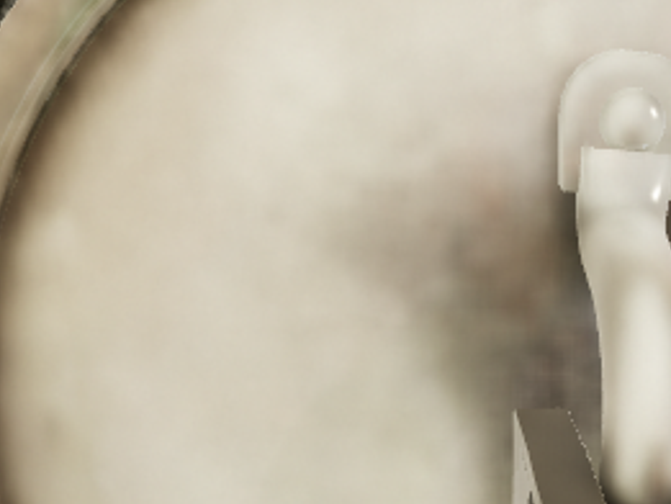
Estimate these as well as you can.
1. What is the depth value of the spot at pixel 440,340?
It's 0.177 metres away.
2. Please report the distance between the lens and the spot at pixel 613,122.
0.169 metres.
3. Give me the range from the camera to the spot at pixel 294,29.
0.177 metres, roughly.
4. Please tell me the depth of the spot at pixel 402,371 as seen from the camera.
Roughly 0.179 metres from the viewpoint.
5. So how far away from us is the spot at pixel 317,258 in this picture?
Roughly 0.178 metres from the viewpoint.
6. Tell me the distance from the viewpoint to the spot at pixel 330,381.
That's 0.180 metres.
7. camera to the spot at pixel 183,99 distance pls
It's 0.181 metres away.
